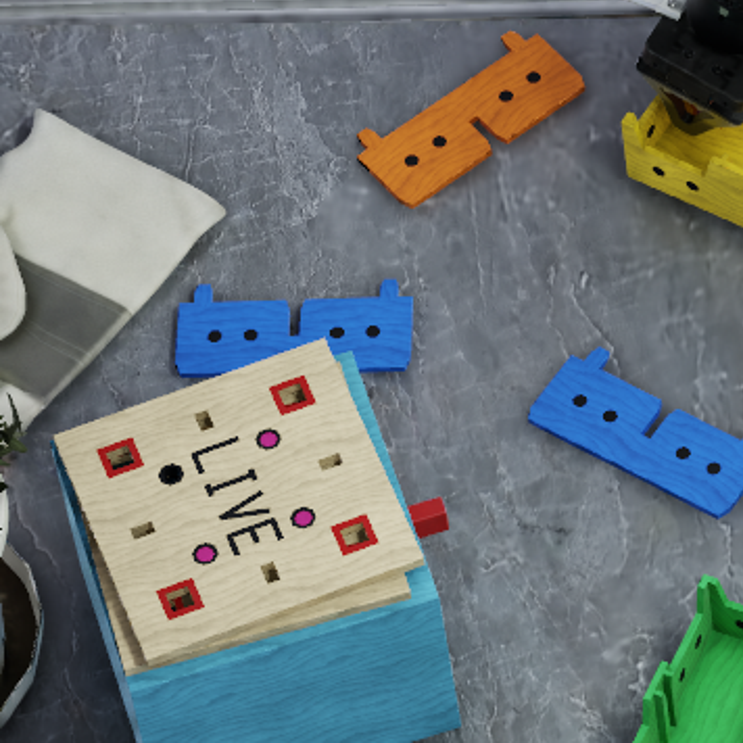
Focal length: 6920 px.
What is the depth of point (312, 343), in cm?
367.7
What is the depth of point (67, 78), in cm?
396.6
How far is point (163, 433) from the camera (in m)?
3.65
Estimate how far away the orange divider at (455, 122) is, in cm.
408.9
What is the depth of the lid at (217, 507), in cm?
359.0
